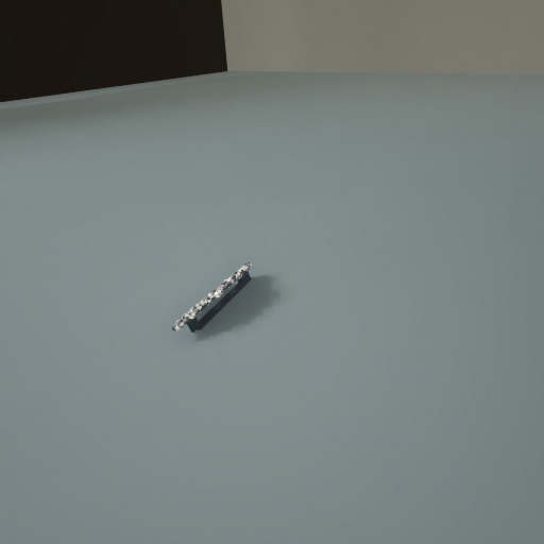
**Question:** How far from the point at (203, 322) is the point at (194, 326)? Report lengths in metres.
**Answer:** Just about 0.004 m.

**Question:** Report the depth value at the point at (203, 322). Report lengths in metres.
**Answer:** I'd estimate 0.122 m.

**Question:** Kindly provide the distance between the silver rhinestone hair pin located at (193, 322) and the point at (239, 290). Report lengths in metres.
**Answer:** About 0.024 m, straight-line.

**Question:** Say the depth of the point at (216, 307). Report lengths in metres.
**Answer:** It's about 0.129 m away.

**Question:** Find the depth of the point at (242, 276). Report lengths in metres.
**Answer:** That's 0.139 m.

